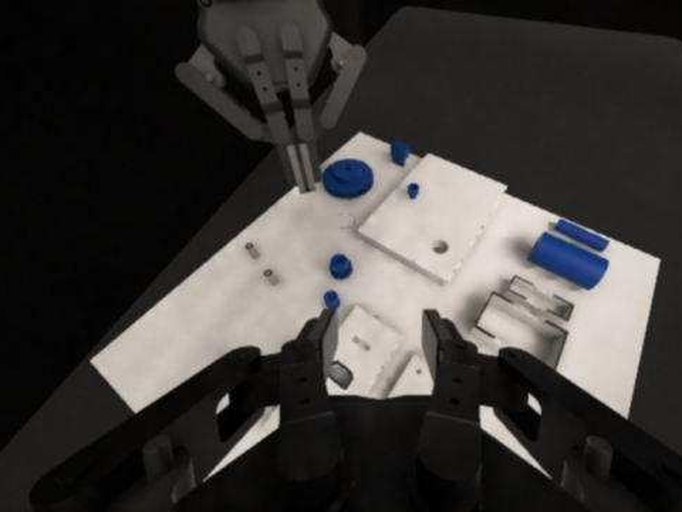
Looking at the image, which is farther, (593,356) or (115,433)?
(593,356)

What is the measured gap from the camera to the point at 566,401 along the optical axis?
71 mm

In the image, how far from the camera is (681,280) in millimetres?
238

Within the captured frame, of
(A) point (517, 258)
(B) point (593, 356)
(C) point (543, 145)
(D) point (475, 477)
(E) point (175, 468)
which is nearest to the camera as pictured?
(D) point (475, 477)

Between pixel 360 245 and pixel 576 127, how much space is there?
37.7cm

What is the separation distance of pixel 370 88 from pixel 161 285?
422mm

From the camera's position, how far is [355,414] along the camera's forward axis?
0.251 feet

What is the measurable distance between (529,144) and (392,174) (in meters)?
0.205

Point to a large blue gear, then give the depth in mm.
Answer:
(347, 178), 338 mm

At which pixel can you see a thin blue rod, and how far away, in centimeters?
[564,225], 27.0 centimeters

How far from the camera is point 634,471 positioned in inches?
2.07

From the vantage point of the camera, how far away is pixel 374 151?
389mm

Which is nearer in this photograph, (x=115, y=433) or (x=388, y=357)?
(x=115, y=433)

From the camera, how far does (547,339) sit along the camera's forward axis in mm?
227

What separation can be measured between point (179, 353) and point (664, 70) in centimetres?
83.6

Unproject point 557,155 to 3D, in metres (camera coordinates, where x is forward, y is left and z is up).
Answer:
(0.351, -0.297, 0.136)

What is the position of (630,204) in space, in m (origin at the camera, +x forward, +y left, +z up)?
(0.294, -0.346, 0.062)

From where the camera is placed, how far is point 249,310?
0.286m

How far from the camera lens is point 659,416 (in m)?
0.189

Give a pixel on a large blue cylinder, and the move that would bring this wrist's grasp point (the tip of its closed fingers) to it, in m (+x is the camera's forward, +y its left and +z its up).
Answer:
(581,263), offset (0.077, -0.194, 0.032)
